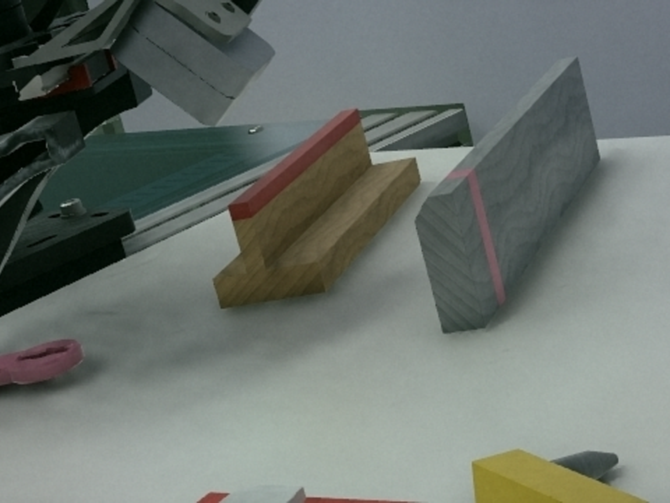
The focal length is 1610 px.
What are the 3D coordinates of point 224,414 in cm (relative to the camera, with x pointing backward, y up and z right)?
(-48.1, -4.9, -3.3)

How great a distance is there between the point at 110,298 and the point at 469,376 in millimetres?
233

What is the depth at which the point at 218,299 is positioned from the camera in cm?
59.0

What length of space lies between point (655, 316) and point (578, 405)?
0.201 feet

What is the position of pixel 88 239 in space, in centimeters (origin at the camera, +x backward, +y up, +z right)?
(-71.6, 0.5, -10.9)

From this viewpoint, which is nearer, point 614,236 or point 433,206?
point 433,206

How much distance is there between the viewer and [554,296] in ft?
1.661

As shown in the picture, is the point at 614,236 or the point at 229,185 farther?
the point at 229,185

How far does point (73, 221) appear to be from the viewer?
74.2 centimetres

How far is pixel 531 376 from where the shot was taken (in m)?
0.445

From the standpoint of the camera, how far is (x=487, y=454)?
401mm

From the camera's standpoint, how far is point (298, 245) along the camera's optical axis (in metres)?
0.603

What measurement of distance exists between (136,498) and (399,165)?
28.7 centimetres

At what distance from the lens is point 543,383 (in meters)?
0.438

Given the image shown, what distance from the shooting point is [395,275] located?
1.887 ft

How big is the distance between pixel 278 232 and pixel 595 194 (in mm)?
121

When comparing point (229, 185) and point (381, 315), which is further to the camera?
point (229, 185)

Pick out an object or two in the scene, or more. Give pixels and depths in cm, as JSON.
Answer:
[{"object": "stepped wooden block", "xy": [285, 254], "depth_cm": 59.4}, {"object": "grey plank", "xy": [475, 278], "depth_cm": 49.0}]
